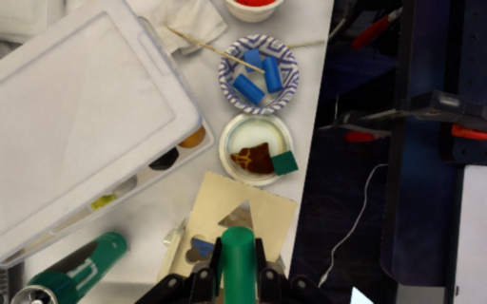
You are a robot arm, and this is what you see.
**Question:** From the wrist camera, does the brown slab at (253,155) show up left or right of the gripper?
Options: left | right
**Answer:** right

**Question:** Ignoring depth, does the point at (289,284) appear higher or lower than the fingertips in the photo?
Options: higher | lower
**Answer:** lower

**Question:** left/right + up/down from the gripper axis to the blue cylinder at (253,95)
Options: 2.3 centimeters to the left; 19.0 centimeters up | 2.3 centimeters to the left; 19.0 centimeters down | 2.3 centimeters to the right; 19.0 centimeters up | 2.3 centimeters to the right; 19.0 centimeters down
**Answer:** 2.3 centimeters to the right; 19.0 centimeters up

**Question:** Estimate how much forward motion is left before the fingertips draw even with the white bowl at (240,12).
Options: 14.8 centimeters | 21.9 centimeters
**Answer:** 14.8 centimeters

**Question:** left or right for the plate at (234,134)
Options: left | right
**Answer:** left

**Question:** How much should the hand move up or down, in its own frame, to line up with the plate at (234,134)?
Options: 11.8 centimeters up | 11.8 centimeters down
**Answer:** 11.8 centimeters up

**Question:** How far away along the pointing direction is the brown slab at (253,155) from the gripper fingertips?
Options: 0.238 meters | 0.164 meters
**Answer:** 0.164 meters

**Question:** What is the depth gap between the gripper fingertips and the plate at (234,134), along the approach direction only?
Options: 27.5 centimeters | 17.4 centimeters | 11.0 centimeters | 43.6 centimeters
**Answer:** 17.4 centimeters

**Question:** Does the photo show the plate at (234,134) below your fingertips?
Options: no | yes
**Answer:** no

